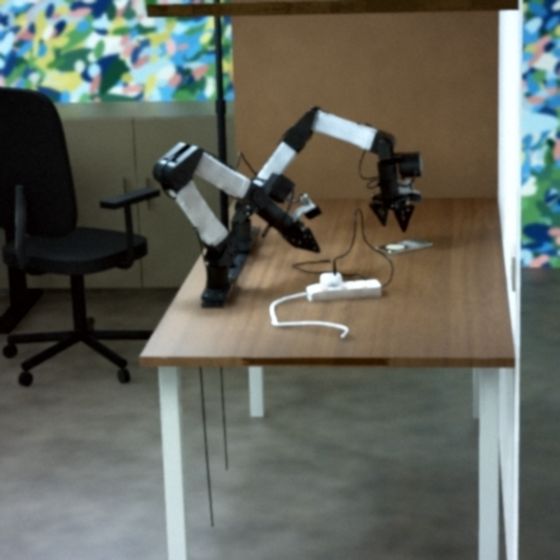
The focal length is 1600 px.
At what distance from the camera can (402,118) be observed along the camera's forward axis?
17.436 feet

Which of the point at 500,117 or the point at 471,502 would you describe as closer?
the point at 471,502

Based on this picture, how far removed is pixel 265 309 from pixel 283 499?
0.919m

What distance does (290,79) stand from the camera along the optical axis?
5.319 meters

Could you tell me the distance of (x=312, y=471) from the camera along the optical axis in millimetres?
5075

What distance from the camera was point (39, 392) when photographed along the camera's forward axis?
19.312 ft

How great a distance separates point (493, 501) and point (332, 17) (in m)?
1.999

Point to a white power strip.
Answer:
(360, 292)

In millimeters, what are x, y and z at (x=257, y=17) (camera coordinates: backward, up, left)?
(-5275, 866, 73)

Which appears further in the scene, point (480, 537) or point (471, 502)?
point (471, 502)

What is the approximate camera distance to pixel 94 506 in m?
4.860

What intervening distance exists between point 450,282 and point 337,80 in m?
1.187

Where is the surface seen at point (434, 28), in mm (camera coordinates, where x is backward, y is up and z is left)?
(-5224, 820, -504)

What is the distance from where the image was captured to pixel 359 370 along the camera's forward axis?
19.730ft

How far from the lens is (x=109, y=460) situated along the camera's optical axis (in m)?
5.215

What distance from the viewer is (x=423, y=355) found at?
12.316ft

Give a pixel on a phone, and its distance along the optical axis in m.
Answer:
[395, 248], 4.706 m

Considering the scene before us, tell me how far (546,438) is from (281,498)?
3.198ft

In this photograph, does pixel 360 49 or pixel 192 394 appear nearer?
pixel 360 49
